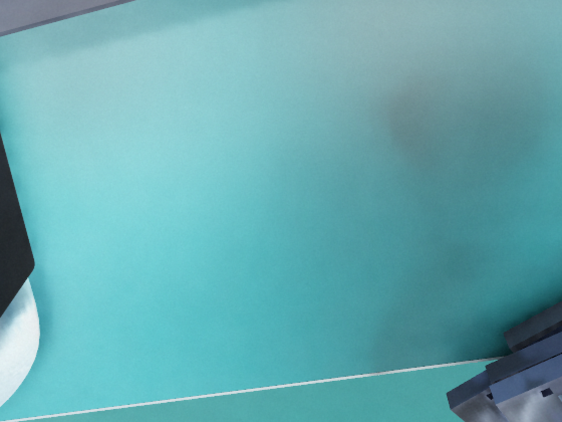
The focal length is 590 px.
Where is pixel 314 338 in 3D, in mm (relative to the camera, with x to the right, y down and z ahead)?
(12, 45, 206)

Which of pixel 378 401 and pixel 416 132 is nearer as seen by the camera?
pixel 416 132

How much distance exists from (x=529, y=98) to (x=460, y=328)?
0.262 feet

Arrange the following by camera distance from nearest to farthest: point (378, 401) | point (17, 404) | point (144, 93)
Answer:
point (144, 93)
point (17, 404)
point (378, 401)

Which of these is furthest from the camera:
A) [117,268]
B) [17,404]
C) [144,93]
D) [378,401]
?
[378,401]

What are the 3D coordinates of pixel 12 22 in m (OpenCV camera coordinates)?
(-0.060, -0.042, 0.134)

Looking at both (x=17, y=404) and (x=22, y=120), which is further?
(x=17, y=404)

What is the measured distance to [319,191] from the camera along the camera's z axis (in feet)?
0.586

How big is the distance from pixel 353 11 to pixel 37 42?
3.33 inches

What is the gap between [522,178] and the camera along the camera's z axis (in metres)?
0.174

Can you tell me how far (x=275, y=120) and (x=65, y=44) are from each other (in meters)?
0.060

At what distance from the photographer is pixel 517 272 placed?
0.190 metres

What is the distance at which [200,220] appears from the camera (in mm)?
185

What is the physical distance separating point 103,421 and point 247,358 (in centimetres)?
131.3

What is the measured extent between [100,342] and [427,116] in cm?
13.7

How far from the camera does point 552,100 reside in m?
0.163

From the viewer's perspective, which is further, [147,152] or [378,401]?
[378,401]

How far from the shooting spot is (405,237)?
0.185 metres

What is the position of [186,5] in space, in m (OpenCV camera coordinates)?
(-0.025, -0.053, 0.155)

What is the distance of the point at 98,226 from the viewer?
0.616 ft

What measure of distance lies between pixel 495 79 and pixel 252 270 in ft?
0.301

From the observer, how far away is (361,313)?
0.200 m

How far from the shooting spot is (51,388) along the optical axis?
224 mm
